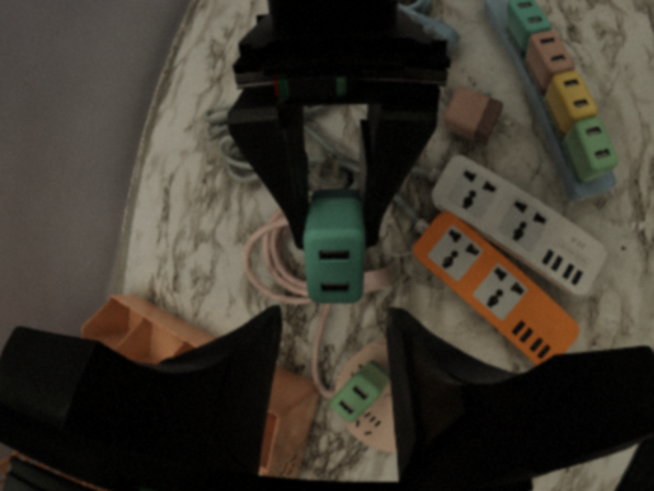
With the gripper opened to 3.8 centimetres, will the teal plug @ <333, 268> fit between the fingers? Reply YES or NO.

YES

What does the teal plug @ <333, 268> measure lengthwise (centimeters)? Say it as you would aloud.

six centimetres

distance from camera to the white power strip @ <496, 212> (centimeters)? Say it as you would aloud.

twenty-six centimetres

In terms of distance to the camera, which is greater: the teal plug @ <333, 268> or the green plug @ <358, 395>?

the green plug

